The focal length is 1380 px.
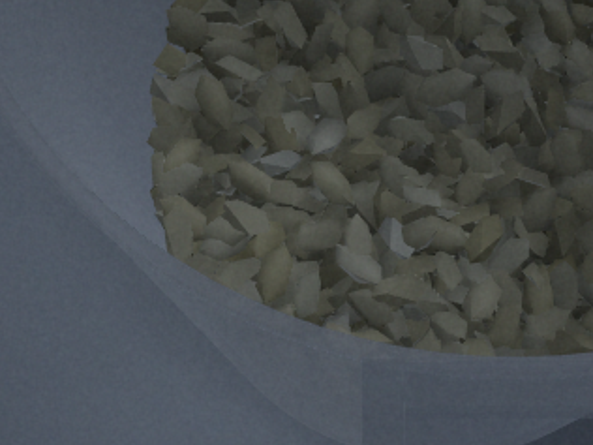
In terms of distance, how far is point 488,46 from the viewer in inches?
5.16

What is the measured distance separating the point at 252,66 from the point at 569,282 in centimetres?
3.6

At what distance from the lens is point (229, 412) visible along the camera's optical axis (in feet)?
0.856

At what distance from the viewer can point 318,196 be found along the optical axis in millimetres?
131

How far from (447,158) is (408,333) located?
17 mm

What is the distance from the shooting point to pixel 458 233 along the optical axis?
0.413ft

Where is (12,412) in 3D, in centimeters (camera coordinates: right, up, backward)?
(-5.3, -3.5, -26.1)

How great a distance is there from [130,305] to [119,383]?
0.050 feet

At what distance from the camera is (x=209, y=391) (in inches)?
10.31

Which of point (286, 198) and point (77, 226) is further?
point (77, 226)

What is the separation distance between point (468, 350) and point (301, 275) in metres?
0.017

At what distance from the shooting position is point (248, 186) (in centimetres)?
12.9

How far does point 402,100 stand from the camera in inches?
5.14

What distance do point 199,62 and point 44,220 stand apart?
0.140 metres

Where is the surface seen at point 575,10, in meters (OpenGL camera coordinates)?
(0.027, 0.020, -0.133)

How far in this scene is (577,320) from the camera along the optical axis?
129mm

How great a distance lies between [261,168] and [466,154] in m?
0.019

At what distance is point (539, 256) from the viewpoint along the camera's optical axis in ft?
0.423

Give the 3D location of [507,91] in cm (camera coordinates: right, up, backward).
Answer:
(2.0, 1.2, -12.9)

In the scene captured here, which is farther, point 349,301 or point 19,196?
point 19,196
